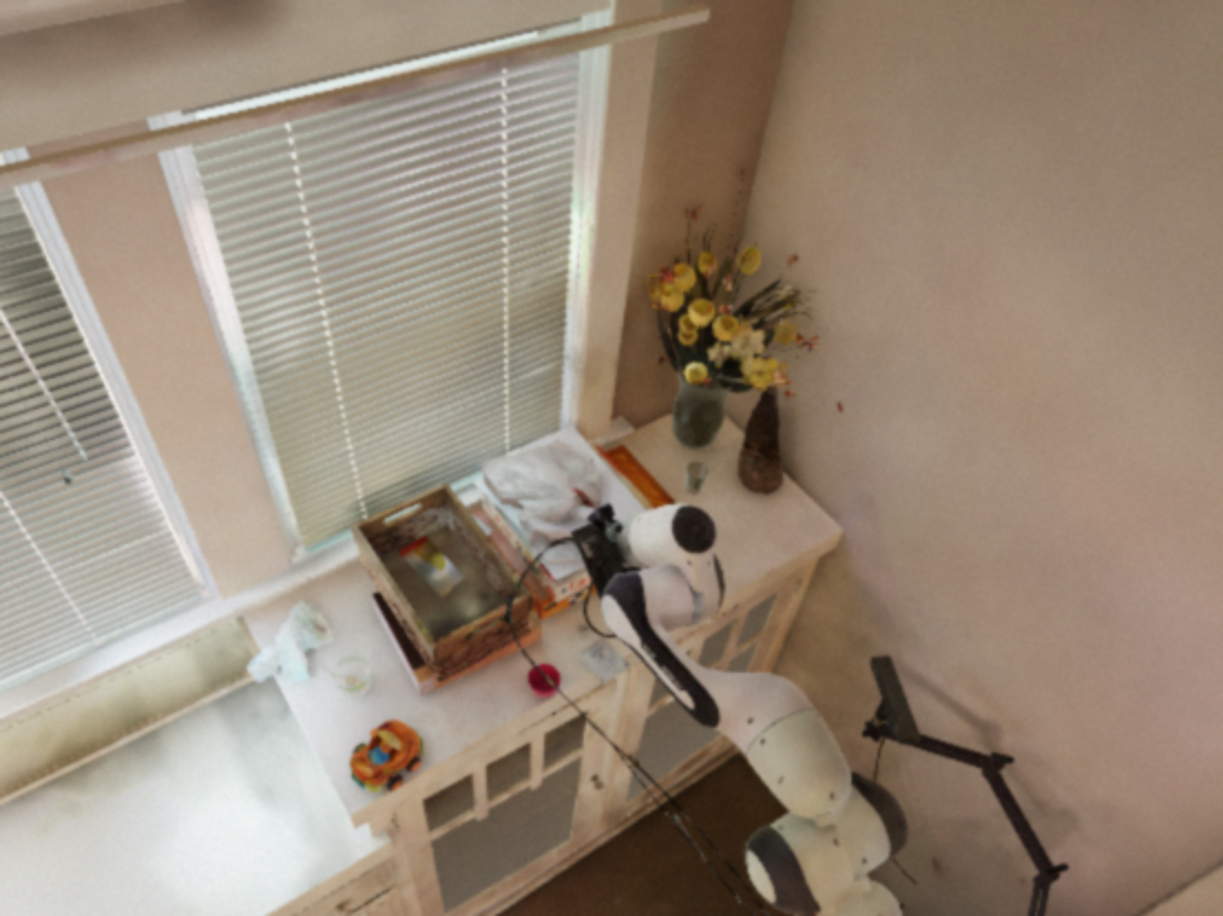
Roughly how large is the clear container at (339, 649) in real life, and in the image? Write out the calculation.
Real span ≈ 11.0 cm
Edges: (329, 635), (371, 682)
Span in the image = √((371 - 329)² + (682 - 635)²) = 63 px
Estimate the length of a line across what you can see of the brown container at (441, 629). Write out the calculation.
Real span ≈ 32.4 cm
Edges: (398, 504), (493, 652)
Span in the image = √((493 - 398)² + (652 - 504)²) = 176 px
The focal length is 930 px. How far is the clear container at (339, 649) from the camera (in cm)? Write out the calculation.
Depth = focal length · real span / span in the image = 930 · 11.0 / 63 = 162.4 cm
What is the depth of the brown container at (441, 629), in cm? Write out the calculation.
Depth = focal length · real span / span in the image = 930 · 32.4 / 176 = 171.2 cm
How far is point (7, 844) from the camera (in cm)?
164.9
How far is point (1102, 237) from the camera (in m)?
1.246
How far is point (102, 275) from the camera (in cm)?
113.1
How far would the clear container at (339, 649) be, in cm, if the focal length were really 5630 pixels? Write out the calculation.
Depth = focal length · real span / span in the image = 5630 · 11.0 / 63 = 983.0 cm
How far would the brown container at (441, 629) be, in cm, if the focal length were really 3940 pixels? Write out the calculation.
Depth = focal length · real span / span in the image = 3940 · 32.4 / 176 = 725.3 cm
